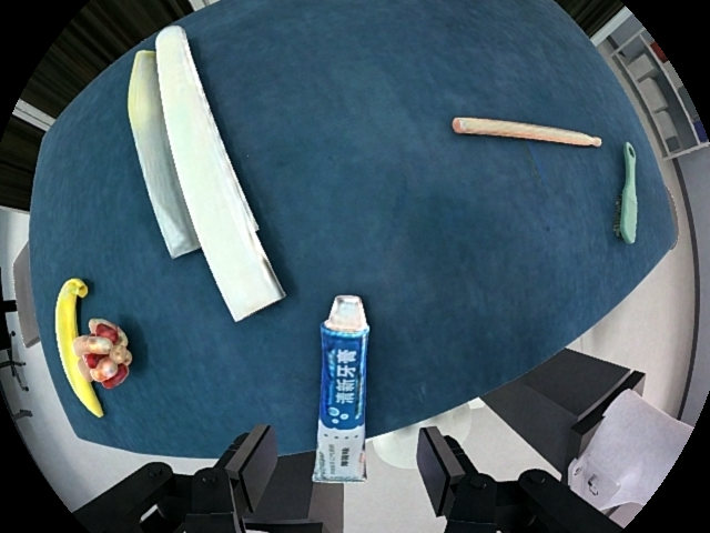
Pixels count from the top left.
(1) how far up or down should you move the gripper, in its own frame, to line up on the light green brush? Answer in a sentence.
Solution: Nudge it 131 mm up.
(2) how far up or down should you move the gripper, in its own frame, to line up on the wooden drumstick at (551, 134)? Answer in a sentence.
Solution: Nudge it 227 mm up.
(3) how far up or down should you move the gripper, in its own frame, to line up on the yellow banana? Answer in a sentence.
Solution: Nudge it 32 mm up.
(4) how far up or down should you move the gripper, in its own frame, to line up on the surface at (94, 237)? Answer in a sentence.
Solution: Nudge it 120 mm up.
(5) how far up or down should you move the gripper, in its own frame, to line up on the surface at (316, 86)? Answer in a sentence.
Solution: Nudge it 258 mm up.
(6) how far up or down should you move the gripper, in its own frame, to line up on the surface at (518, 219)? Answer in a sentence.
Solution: Nudge it 130 mm up.
